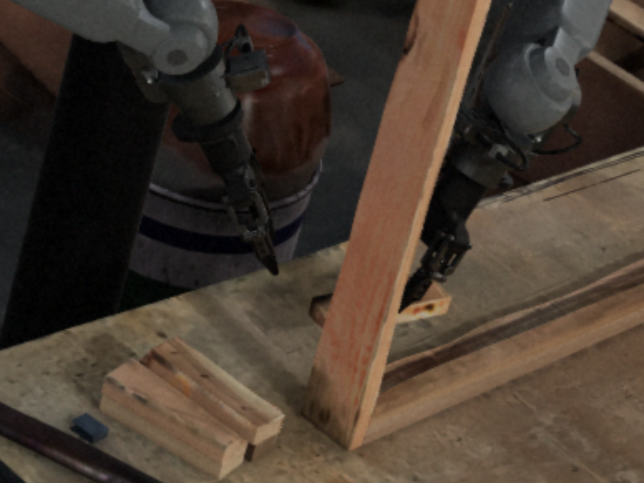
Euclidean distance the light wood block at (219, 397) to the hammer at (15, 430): 0.22 m
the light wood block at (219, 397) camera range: 4.48 m
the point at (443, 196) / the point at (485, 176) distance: 0.06 m
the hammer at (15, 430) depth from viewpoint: 4.43 m
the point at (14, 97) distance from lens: 6.36 m
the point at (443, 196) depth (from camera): 4.63 m
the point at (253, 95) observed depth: 5.44 m
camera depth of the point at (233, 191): 4.56 m
